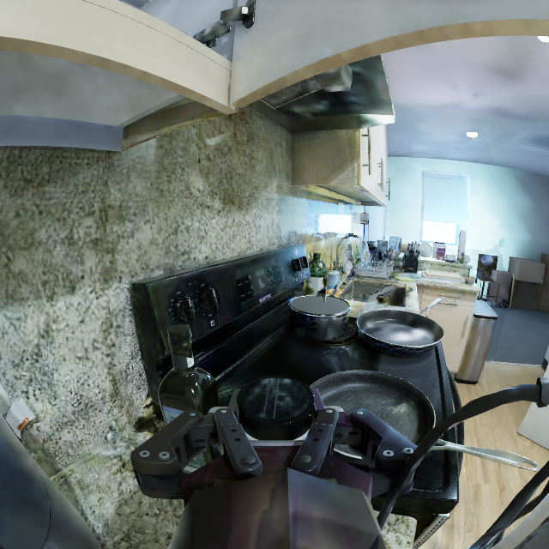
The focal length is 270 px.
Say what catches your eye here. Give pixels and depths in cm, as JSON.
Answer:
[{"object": "pot", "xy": [311, 329], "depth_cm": 82.8}, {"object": "frying pan", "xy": [384, 328], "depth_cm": 92.0}, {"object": "black oven", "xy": [423, 539], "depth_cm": 27.0}]

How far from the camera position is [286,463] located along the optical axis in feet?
0.332

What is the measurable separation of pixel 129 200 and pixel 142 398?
17.05 inches

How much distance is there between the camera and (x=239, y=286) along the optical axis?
68.1cm

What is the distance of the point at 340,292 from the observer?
1566 millimetres

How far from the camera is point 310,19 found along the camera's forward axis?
163 mm

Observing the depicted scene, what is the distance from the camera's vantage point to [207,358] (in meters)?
0.596

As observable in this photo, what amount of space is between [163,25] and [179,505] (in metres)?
0.651

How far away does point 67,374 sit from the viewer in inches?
14.02

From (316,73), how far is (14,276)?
18.72 inches

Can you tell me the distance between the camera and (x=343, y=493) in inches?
2.48

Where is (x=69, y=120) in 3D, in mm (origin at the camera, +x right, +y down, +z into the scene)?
(-343, -258, 303)

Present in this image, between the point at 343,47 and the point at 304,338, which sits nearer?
the point at 343,47

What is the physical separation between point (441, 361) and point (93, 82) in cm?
99.0

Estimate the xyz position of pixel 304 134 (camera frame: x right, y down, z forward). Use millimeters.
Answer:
(128, -587, 1012)

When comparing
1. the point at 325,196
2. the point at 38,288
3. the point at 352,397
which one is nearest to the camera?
the point at 38,288

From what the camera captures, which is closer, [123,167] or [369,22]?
[369,22]

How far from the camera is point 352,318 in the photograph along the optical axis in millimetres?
1038
